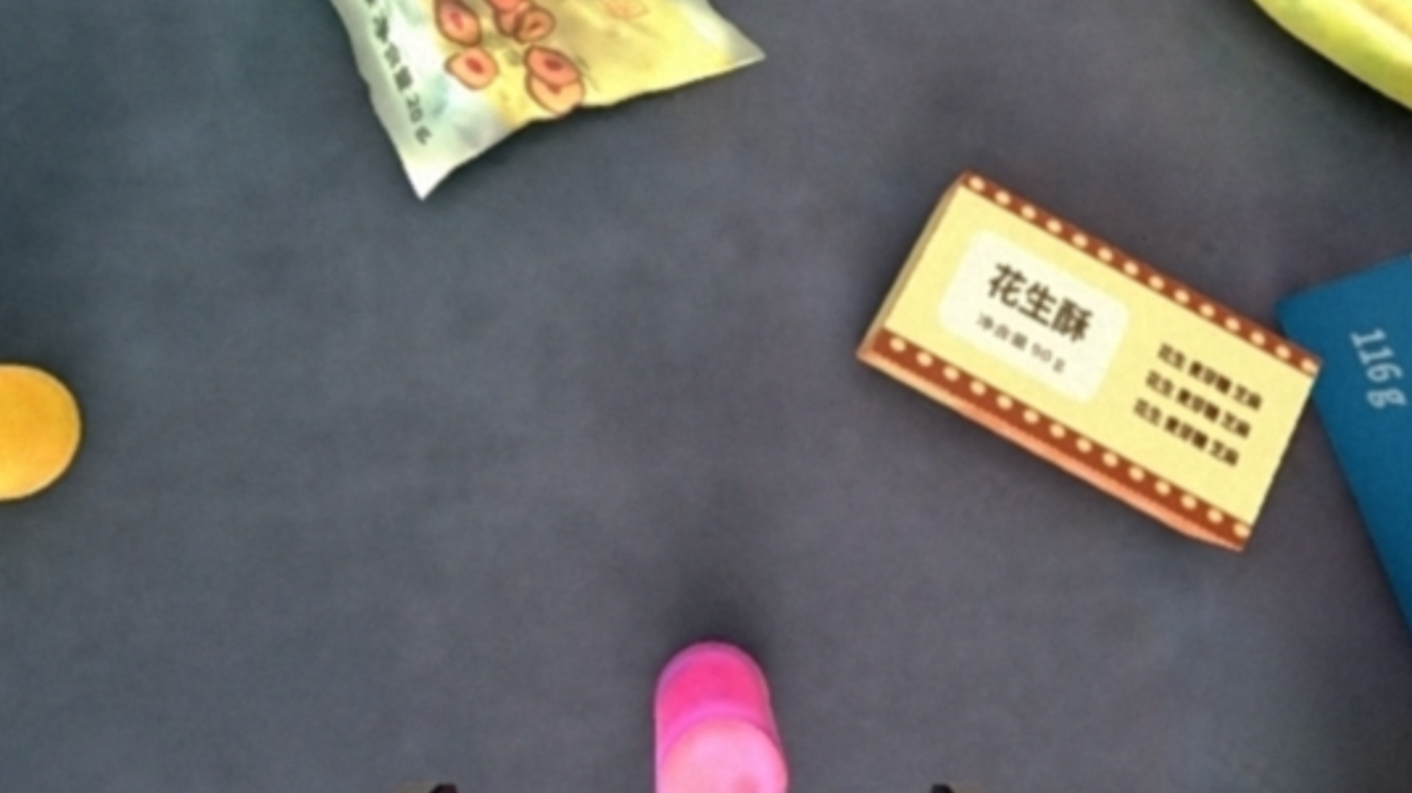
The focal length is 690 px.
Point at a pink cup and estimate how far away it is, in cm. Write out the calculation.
Pixel: (712, 789)
Edge pixels: (656, 748), (779, 744)
Apparent span = √((779 − 656)² + (748 − 744)²) = 123 px
Real span ≈ 2.7 cm
Distance = focal length × real span ÷ apparent span = 690 × 2.7 ÷ 123 = 15.1 cm
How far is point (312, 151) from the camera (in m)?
0.21
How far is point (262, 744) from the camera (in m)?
0.19
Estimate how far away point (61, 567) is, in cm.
19.1
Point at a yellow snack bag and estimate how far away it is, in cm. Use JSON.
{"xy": [449, 48], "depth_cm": 19.9}
